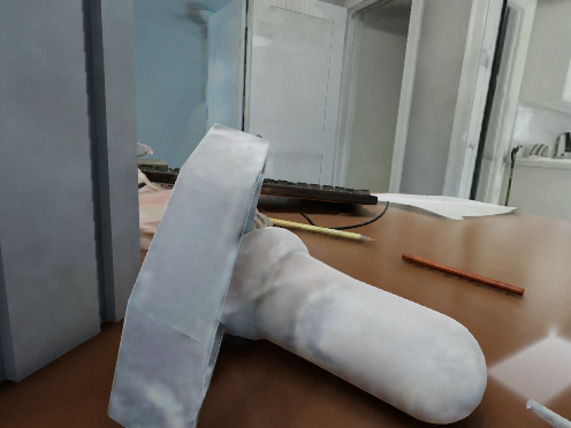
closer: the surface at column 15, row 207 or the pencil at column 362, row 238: the surface at column 15, row 207
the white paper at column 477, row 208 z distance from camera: 54 cm
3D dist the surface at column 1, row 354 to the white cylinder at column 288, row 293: 10 cm
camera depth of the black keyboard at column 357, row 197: 43 cm
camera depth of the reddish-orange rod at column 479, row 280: 21 cm
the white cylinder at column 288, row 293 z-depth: 12 cm
